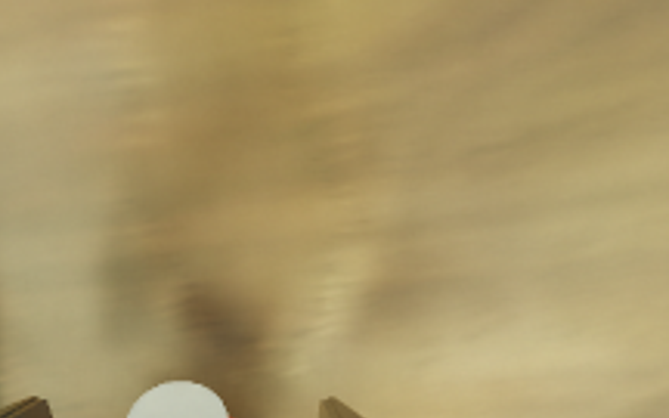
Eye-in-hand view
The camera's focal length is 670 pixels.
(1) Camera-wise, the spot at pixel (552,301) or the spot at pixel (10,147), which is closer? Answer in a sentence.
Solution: Measured from the camera, the closer of the spot at pixel (552,301) and the spot at pixel (10,147) is the spot at pixel (10,147).
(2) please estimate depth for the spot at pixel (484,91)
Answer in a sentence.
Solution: Measured from the camera, the spot at pixel (484,91) is 112mm away.
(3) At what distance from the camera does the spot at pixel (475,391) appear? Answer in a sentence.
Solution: The spot at pixel (475,391) appears at a camera distance of 133mm.
